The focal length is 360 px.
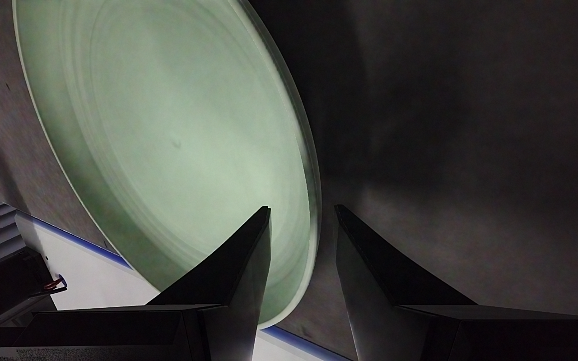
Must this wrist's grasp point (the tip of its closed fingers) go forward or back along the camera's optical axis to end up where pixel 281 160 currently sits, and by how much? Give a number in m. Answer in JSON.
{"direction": "forward", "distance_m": 0.018}

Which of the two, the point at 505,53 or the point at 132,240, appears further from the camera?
the point at 132,240

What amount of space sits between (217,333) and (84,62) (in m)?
0.194

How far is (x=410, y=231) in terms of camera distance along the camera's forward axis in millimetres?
130

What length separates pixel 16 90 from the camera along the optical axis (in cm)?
30.0

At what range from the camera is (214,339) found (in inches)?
2.51

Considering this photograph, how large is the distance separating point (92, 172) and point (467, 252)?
22.4 cm

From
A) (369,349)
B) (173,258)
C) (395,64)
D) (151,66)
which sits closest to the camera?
(369,349)

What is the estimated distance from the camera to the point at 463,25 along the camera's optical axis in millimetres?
94

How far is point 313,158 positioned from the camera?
0.112 m

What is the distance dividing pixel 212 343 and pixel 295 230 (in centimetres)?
9.5

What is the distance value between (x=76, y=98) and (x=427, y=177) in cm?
20.6

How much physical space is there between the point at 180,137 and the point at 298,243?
0.080 meters

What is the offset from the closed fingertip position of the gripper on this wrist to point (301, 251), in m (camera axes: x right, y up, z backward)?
(0.001, -0.017, -0.025)

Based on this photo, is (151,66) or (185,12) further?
(151,66)

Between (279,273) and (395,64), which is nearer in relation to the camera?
(395,64)

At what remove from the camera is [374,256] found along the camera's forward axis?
9.0 centimetres

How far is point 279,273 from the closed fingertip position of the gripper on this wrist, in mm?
54

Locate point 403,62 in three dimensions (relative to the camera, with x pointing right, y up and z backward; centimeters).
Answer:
(3.4, 3.5, -10.7)

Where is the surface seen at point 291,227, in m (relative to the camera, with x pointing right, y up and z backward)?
(0.001, -0.021, -0.158)

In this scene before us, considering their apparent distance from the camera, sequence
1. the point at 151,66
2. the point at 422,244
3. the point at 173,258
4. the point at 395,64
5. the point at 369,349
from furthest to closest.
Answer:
the point at 173,258 > the point at 151,66 > the point at 422,244 > the point at 395,64 > the point at 369,349

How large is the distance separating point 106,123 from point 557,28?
8.63 inches

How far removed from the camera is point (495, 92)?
96 mm

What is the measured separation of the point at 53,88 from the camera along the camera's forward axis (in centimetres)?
21.3

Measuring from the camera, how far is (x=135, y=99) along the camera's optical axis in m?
0.190

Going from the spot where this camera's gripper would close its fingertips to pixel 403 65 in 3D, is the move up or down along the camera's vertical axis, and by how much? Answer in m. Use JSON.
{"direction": "up", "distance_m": 0.047}

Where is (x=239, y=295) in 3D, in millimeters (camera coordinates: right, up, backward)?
(-11, -26, -81)
